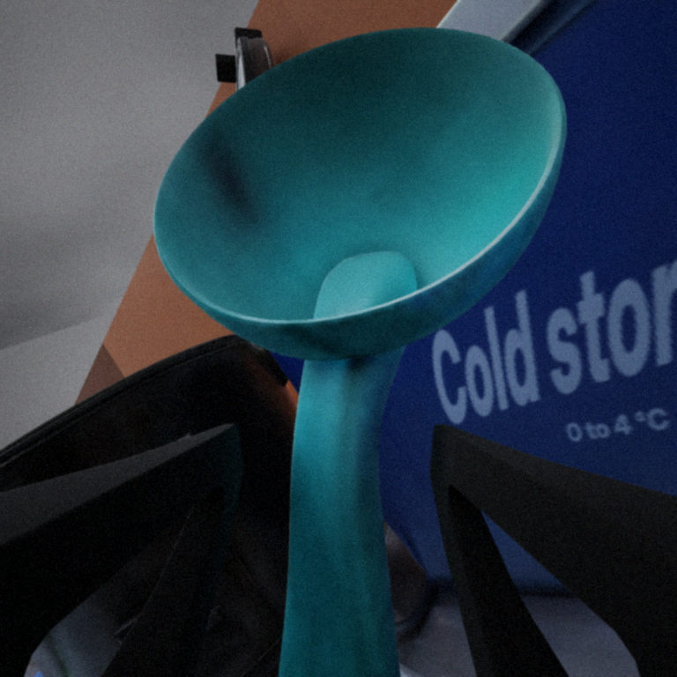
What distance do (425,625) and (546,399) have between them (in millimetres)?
245

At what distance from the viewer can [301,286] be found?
13.2 cm

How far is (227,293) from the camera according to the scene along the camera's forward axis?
0.363 ft

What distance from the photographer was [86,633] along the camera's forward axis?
33.2 centimetres

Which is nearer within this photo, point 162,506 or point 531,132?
point 162,506

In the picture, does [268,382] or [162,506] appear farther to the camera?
[268,382]

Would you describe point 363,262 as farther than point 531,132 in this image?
Yes

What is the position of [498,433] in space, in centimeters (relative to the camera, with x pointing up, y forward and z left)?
(-6.0, 25.0, -10.1)

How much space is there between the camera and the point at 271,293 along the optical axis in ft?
0.409

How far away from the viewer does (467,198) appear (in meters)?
0.120

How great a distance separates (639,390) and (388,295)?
0.165 metres

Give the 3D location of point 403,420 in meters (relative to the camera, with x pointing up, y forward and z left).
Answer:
(-0.061, 0.295, -0.048)

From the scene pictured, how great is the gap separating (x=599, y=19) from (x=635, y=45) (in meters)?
0.017

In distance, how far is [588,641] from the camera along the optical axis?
25.1 centimetres

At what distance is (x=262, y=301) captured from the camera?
119 millimetres

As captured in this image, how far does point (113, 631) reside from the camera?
330mm

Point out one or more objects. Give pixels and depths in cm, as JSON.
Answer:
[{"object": "teal scoop", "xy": [388, 152], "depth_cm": 13.5}, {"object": "black cable", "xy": [429, 589], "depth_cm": 36.5}]

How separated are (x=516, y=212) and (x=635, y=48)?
0.117m
